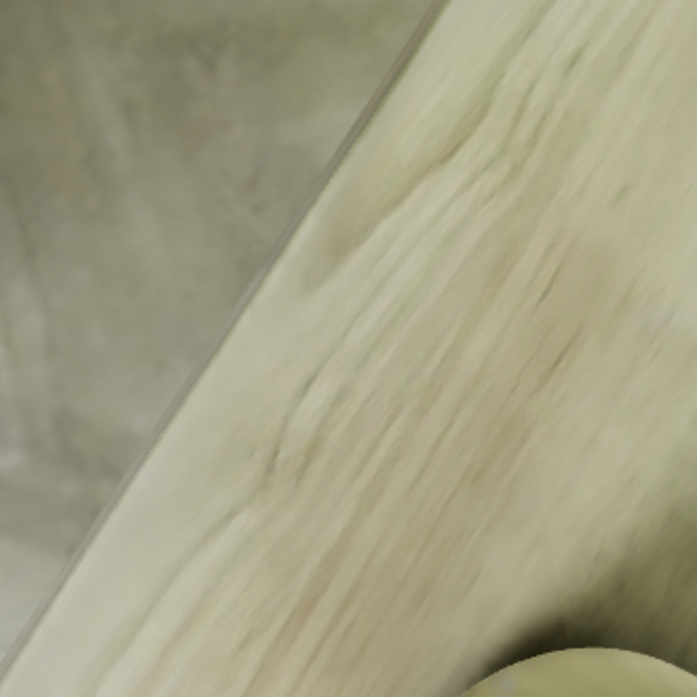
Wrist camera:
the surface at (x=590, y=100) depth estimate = 25.8 cm
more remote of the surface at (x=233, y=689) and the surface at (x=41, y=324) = the surface at (x=41, y=324)
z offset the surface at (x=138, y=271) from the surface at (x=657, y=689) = 70.6 cm
